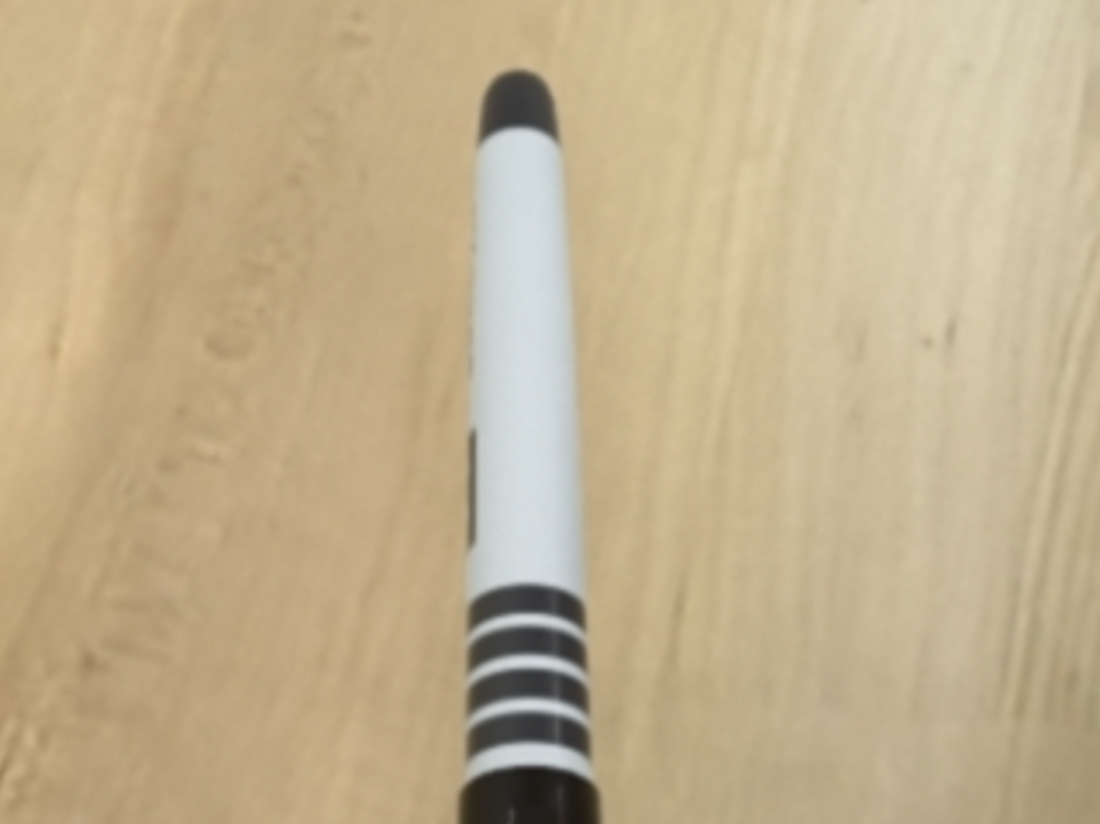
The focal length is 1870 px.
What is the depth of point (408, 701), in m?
0.234
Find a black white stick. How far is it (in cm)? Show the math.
Location: (522, 225)
Endpoints: (469, 425), (579, 425)
Apparent size = 579 - 469 = 110 px
Real size ≈ 1.0 cm
Distance = focal length * real size / apparent size = 1870 * 1.0 / 110 = 17.0 cm
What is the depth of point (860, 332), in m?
0.265
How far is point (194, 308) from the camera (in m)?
0.259
